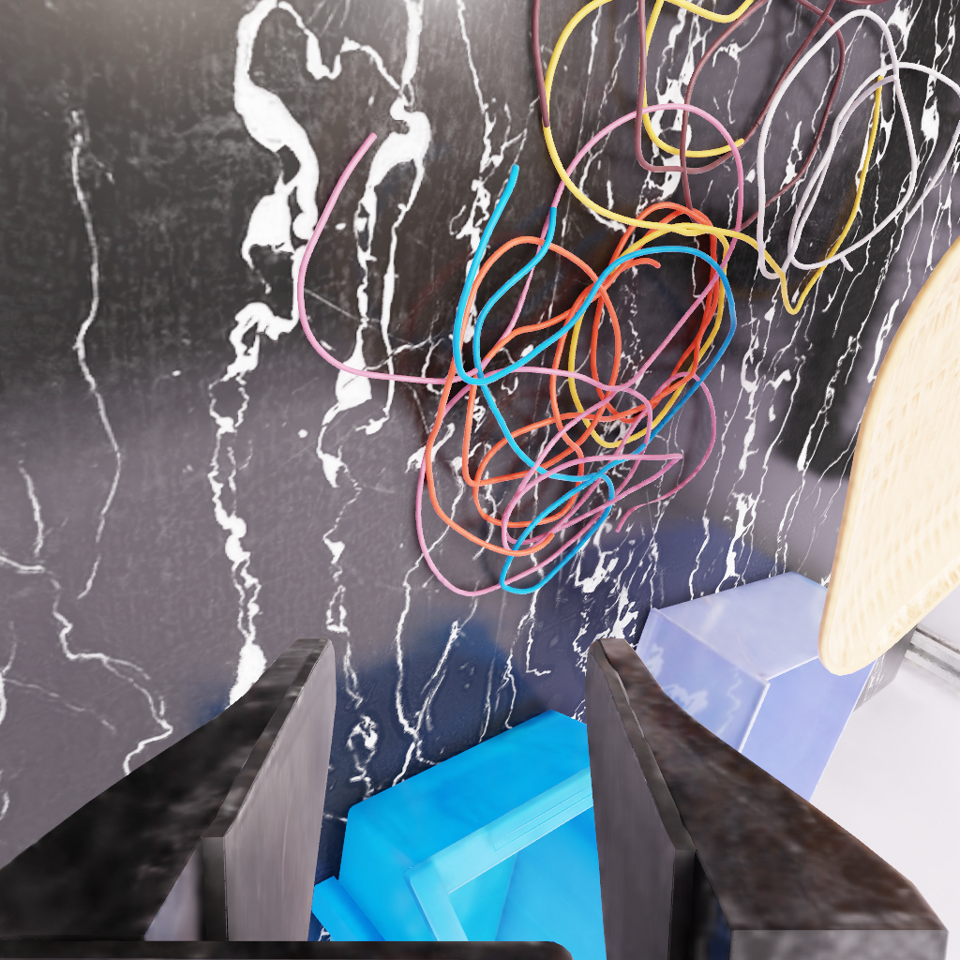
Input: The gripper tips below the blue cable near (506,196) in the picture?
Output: yes
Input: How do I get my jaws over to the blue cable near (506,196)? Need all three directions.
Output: right 1.0 cm / up 10.0 cm / forward 13.9 cm
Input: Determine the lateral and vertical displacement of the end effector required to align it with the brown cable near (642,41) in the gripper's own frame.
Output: right 5.5 cm / up 15.2 cm
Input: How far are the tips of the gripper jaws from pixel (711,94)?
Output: 29.0 cm
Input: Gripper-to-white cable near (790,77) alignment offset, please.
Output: right 12.0 cm / up 15.1 cm
